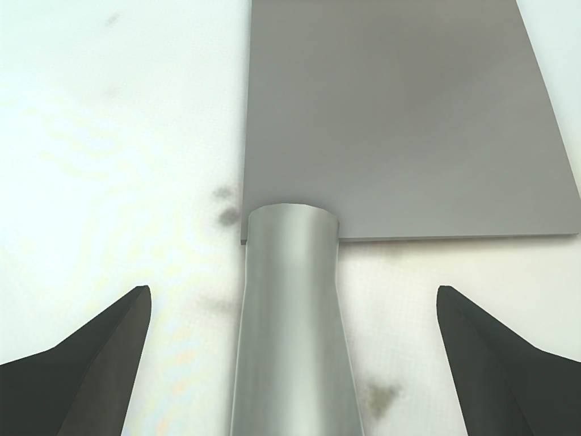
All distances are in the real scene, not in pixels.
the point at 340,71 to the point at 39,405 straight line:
140 millimeters
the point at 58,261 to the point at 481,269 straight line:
112 millimeters
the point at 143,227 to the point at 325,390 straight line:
73 millimeters
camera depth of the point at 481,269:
155 millimeters
